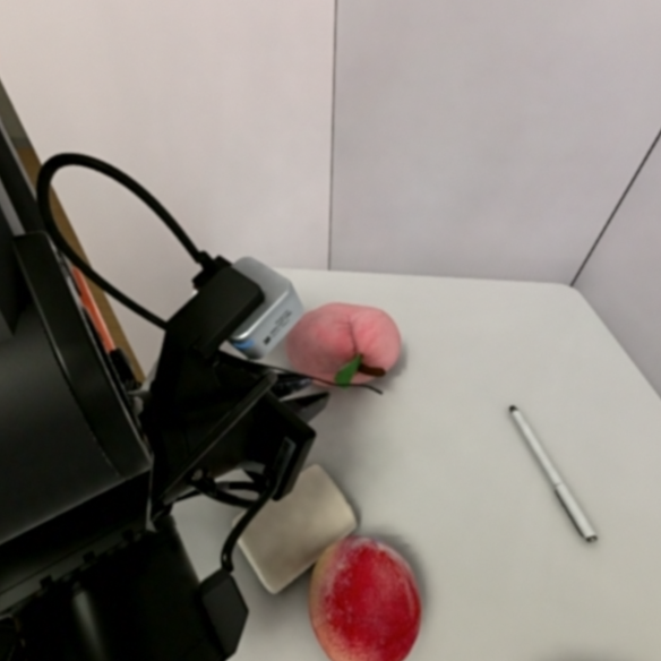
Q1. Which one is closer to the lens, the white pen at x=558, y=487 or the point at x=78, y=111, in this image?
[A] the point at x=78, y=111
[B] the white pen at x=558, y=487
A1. [B]

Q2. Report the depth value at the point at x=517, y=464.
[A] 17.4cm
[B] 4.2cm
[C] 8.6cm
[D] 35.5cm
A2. [D]

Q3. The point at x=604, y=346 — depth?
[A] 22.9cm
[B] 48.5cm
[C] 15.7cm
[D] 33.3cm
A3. [B]

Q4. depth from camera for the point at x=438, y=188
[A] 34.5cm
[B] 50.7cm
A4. [B]

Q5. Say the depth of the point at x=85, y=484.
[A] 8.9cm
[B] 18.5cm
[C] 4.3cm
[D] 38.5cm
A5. [A]

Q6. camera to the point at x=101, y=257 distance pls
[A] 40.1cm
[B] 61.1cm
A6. [B]

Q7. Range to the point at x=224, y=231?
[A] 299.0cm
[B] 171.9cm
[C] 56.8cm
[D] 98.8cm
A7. [C]

